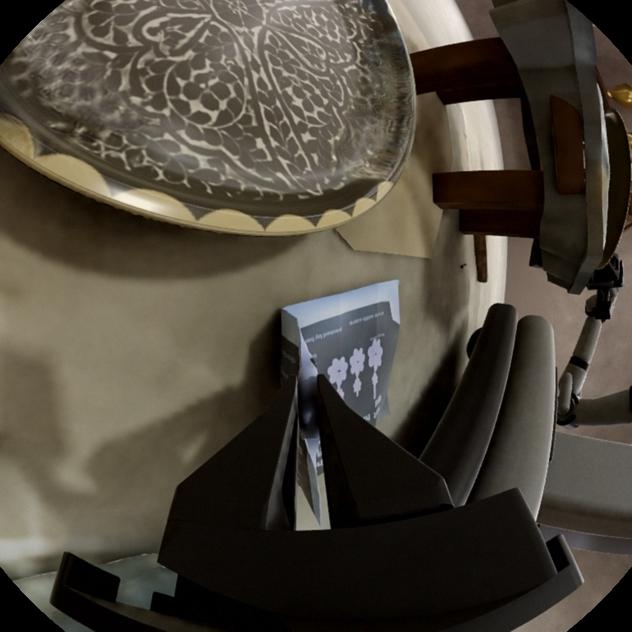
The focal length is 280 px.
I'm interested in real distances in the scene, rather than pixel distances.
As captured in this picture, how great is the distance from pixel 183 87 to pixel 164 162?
4.2 cm

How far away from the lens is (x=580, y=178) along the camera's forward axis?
0.165 m

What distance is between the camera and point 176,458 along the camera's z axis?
0.115m

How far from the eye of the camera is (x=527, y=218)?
0.347m

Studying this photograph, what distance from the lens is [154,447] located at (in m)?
0.106

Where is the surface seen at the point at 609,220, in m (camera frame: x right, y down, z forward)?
(0.390, -0.126, 0.204)

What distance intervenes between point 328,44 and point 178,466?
0.912 ft

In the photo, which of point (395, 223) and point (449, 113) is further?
point (449, 113)

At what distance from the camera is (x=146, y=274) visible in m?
0.098

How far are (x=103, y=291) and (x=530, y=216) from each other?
53.1 cm

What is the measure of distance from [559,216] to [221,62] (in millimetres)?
326

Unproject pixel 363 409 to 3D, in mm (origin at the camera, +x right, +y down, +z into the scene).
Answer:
(41, 81, 230)

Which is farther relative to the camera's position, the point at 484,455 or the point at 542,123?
the point at 484,455

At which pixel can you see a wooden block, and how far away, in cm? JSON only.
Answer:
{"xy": [484, 260], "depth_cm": 56.3}

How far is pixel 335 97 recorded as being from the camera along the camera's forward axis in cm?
14.1

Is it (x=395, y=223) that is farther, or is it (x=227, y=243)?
(x=395, y=223)

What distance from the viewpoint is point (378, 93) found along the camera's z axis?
0.518 ft

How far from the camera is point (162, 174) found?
2.92 inches
